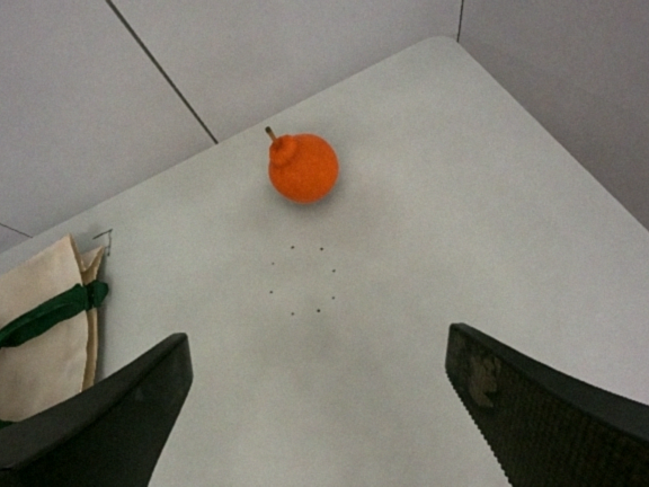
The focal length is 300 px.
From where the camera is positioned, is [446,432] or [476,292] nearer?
[446,432]

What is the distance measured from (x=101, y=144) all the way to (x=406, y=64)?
1.477ft

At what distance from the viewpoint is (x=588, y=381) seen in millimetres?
247

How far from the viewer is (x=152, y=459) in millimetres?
84

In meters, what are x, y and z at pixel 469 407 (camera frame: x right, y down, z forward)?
(0.049, 0.056, 0.106)

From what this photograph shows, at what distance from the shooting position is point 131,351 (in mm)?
348

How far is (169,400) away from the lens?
95mm

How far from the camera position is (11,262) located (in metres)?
0.470

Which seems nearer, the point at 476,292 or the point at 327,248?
the point at 476,292

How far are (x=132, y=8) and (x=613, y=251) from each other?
0.522 metres

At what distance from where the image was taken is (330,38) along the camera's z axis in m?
0.401

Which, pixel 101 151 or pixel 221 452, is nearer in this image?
pixel 221 452

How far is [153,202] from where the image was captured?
440 mm

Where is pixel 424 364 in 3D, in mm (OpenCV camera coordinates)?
(88, 109, 275)

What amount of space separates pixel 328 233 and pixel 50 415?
0.298 meters

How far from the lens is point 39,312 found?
0.356 meters

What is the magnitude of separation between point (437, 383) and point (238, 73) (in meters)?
0.431

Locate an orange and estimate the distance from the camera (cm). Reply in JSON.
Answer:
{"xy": [294, 178], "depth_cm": 31.4}
